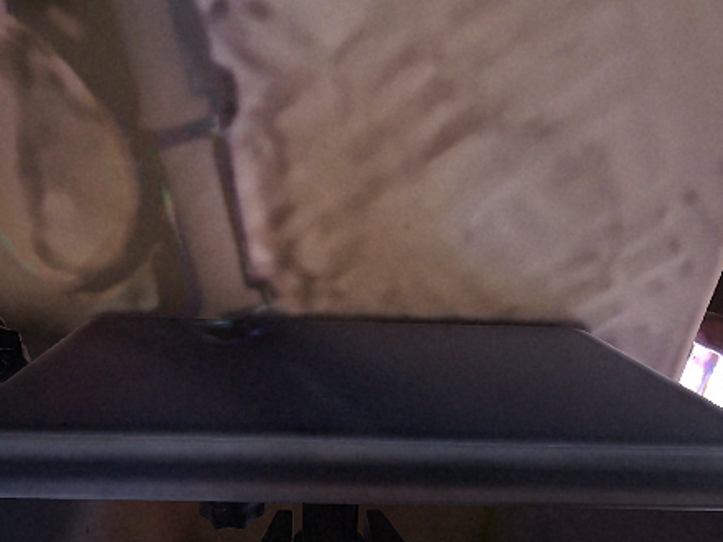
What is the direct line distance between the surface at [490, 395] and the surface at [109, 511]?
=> Close to 115 mm.
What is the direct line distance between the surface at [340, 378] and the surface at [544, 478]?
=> Close to 37 mm.
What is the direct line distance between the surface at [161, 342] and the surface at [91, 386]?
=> Close to 22 mm.
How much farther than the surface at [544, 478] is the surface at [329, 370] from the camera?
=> The surface at [329, 370] is 22 mm farther back.
